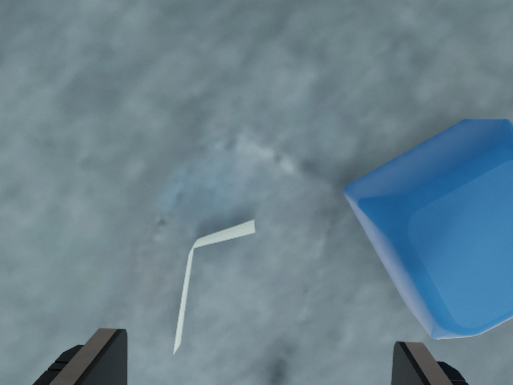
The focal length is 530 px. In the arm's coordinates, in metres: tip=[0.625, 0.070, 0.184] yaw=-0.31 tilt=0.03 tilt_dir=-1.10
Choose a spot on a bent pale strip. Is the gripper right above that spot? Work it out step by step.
Bent pale strip: pixel (212, 237)
Where the gripper would land: (260, 272)
Gap right in the image ~ -0.022 m
Gap up in the image ~ 0.016 m
Image right, in the arm's axes = (cos(yaw), sin(yaw)) = (cos(-0.31), sin(-0.31)) = (0.952, -0.305)
Image up, in the arm's axes = (-sin(yaw), cos(yaw)) = (0.305, 0.952)
Move = gap right * image right + gap up * image up = -0.022 * (0.952, -0.305) + 0.016 * (0.305, 0.952) = (-0.016, 0.022) m
Target = tip + move = (0.625, 0.070) + (-0.016, 0.022) = (0.609, 0.092) m
Length of the move = sqrt((-0.016)**2 + 0.022**2) = 0.027 m
Lined up (within 0.02 m)? 0.027 >= 0.02, so no
